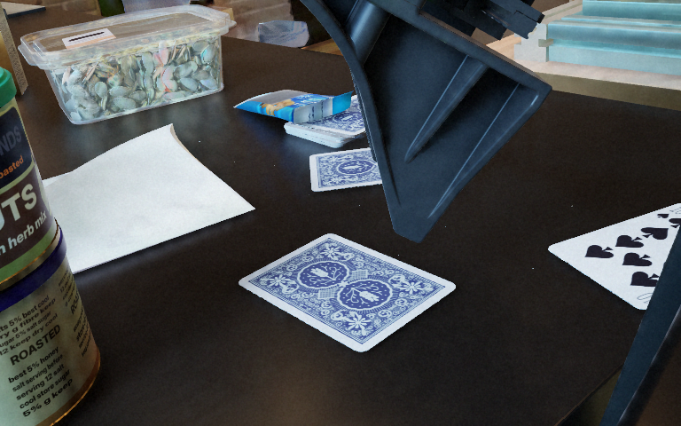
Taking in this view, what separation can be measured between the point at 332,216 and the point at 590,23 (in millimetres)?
422

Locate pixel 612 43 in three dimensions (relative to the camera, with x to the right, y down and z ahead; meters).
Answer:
(0.262, -0.164, 0.656)

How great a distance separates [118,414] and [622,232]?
9.73 inches

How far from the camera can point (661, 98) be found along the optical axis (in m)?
0.607

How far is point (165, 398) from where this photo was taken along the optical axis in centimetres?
26.5

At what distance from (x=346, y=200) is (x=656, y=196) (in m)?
0.173

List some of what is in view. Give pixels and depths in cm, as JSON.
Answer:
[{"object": "white rectangular sheet", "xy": [129, 205], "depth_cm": 42.2}, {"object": "snack bar wrapper", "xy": [274, 104], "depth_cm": 54.2}]

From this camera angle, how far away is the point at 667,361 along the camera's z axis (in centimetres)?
9.6

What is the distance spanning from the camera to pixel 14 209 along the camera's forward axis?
0.227 m

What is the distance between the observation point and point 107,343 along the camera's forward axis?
30.2cm

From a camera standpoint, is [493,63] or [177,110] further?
[177,110]

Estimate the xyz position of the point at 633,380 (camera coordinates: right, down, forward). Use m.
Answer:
(0.084, 0.048, 0.195)

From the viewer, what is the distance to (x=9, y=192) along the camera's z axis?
224mm

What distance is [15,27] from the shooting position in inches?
46.72

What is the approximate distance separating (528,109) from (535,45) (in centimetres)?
53.1

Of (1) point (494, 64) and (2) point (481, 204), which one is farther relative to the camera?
(2) point (481, 204)

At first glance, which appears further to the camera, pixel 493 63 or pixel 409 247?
pixel 409 247

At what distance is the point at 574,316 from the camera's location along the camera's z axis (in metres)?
0.284
